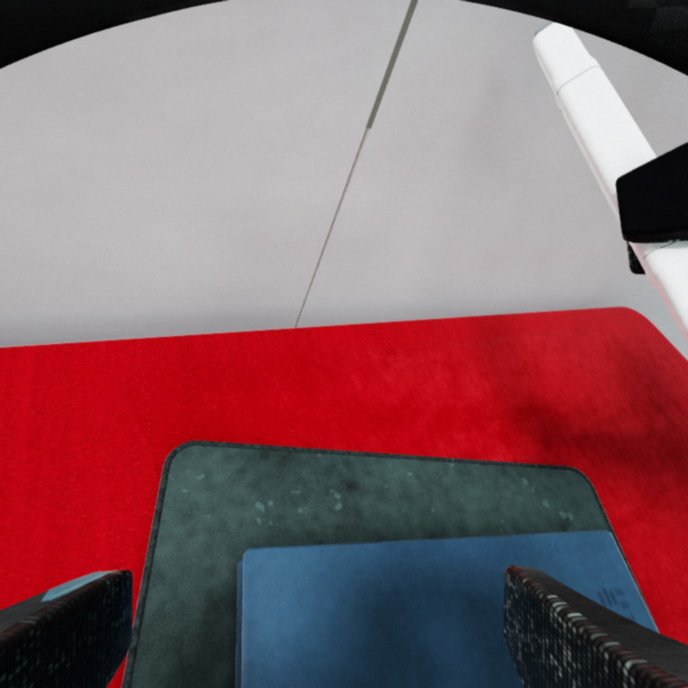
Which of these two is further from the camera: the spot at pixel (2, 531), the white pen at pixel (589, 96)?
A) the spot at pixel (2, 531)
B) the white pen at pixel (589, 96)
A

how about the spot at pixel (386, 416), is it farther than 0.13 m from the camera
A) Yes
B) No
A

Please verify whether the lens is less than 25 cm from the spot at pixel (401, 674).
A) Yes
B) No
A

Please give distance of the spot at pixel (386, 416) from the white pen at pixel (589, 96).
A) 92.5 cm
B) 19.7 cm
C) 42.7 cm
B

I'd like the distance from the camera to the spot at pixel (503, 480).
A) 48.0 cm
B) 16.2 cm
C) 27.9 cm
C

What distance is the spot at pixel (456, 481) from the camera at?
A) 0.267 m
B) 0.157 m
A

